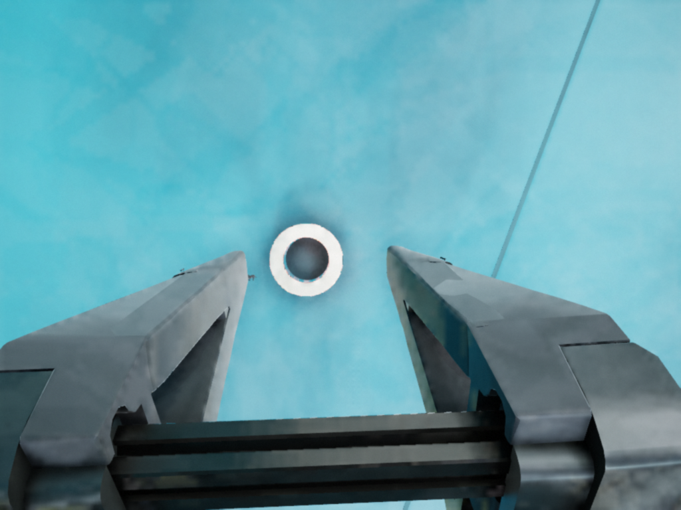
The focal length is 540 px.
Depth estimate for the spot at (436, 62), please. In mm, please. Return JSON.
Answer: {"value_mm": 190}
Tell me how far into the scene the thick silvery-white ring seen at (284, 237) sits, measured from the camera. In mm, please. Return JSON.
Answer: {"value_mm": 180}
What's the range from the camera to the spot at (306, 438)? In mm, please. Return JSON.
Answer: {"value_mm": 87}
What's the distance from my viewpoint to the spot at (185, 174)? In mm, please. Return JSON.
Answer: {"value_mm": 189}
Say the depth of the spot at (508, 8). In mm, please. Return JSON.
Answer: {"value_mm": 190}
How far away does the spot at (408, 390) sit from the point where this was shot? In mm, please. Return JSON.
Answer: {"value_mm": 194}
